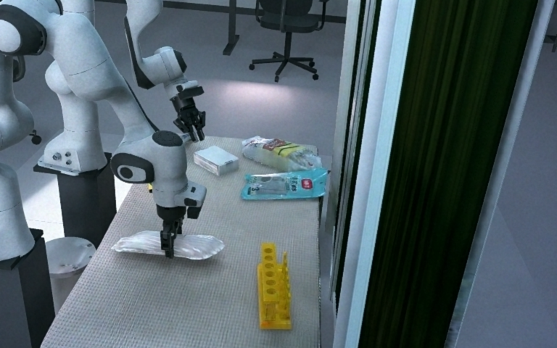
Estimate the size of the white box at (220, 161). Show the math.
True size ≈ 14.8 cm
Opposite edges: (198, 150), (234, 169)
Size in the image = √((234 - 198)² + (169 - 150)²) = 41 px
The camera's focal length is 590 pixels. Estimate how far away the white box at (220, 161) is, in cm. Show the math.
Depth = focal length · true size / size in the image = 590 · 14.8 / 41 = 213.0 cm
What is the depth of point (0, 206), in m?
1.461
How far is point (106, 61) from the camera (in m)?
1.280
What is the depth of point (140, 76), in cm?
195.9
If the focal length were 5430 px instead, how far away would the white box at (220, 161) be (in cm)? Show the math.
Depth = focal length · true size / size in the image = 5430 · 14.8 / 41 = 1960.1 cm
